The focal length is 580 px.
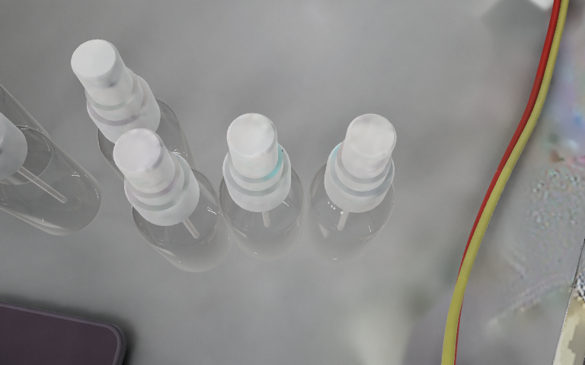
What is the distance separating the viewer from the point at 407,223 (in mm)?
256

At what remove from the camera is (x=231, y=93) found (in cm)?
27.6

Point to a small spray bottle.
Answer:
[349, 190]

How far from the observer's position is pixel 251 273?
24.8cm

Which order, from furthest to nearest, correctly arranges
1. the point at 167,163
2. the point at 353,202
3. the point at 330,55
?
the point at 330,55 → the point at 353,202 → the point at 167,163

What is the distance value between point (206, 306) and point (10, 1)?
185mm

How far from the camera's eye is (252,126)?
15.7cm

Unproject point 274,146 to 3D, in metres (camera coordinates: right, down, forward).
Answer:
(-0.005, -0.010, 0.156)

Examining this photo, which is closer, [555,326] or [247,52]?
[555,326]

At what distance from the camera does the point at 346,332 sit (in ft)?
0.79

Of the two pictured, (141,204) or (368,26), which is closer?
(141,204)

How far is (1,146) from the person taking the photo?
7.13 inches

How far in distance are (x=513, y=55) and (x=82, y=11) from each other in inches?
8.43

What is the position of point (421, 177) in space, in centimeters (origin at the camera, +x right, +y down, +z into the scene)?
(5.8, -0.2, 26.3)

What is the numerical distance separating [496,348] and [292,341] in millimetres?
84

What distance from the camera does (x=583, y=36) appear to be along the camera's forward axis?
0.29 m

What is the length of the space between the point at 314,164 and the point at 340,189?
8.8 cm

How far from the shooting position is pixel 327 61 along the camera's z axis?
0.925ft
